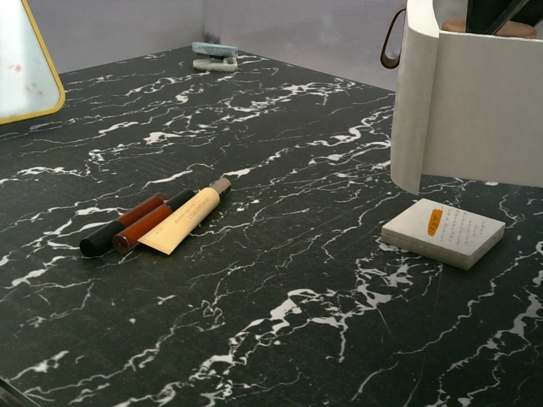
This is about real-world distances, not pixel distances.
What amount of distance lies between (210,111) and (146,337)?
475 mm

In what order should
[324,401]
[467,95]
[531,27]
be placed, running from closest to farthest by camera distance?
[467,95]
[324,401]
[531,27]

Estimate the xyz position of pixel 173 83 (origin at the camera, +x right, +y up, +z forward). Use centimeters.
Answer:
(-12.5, 15.2, 107.1)

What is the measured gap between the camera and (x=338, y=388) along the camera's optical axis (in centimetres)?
50.9

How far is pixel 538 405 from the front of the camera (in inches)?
19.88

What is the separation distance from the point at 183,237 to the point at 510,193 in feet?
1.082

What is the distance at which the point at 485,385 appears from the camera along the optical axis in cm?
52.0

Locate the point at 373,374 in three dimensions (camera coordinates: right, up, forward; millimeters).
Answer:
(63, -107, 524)

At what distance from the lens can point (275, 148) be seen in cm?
88.0

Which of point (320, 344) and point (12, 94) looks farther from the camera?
point (12, 94)

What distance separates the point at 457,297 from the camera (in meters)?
0.618

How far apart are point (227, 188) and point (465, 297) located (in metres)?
0.238

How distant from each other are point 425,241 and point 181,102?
0.434 m

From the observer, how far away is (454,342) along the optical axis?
1.844 ft

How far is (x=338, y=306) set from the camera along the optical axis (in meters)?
0.596

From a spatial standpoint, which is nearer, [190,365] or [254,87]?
[190,365]

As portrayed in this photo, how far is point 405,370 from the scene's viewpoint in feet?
1.740
